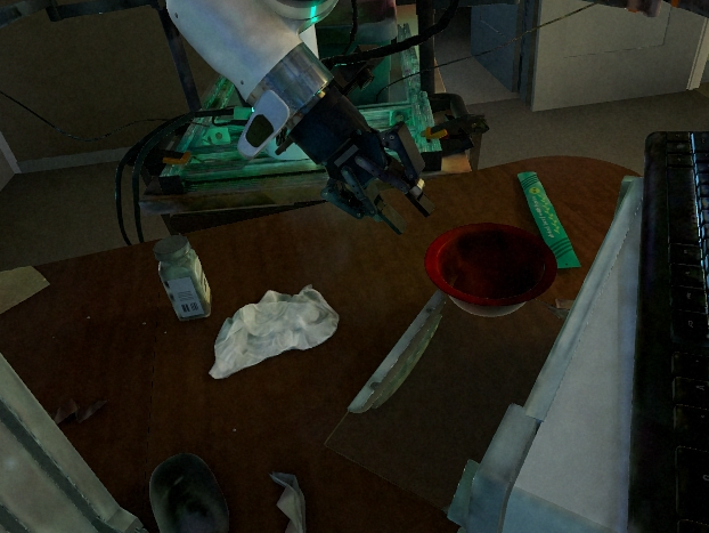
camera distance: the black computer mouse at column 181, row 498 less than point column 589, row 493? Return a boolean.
false

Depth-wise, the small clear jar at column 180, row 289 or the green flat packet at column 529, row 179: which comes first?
Looks like the small clear jar.

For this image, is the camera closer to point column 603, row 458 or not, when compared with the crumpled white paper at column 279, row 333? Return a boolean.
true

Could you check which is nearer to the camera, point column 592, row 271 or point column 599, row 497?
The nearer one is point column 599, row 497.

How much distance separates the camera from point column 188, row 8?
Close to 52.6 cm.

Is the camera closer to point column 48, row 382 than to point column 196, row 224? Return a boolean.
true

